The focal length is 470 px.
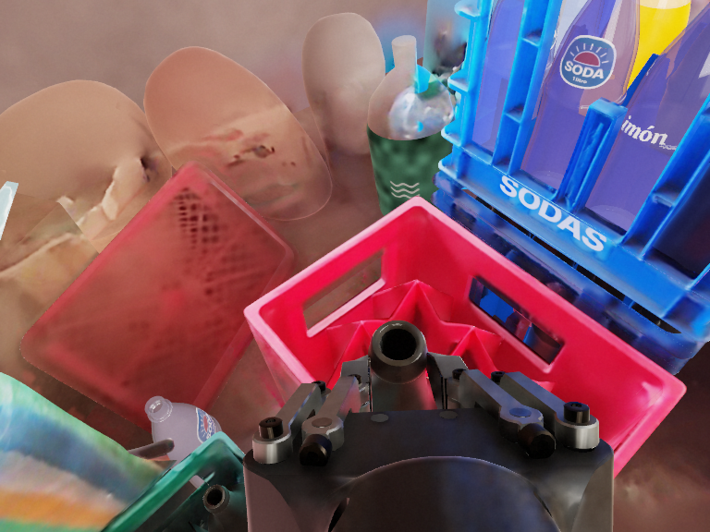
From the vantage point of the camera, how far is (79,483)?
323 mm

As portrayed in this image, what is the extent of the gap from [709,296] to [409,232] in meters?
0.392

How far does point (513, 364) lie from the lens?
73.5 cm

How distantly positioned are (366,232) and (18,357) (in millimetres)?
570

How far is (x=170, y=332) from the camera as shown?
810 mm

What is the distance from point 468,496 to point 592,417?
2.17 inches

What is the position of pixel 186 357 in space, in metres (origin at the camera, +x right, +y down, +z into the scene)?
(-0.295, 0.161, 0.817)

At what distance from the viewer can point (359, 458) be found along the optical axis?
0.116 metres

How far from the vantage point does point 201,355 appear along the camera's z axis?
0.836 metres

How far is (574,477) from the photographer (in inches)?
4.15

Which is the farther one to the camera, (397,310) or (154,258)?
(154,258)

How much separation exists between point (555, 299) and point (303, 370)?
0.322 m

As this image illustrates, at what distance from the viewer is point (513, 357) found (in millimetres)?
724

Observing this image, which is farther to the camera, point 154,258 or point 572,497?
point 154,258

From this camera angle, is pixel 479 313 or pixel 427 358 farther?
pixel 479 313

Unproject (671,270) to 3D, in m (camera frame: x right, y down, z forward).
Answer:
(0.331, 0.004, 0.488)

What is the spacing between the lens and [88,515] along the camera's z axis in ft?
1.305
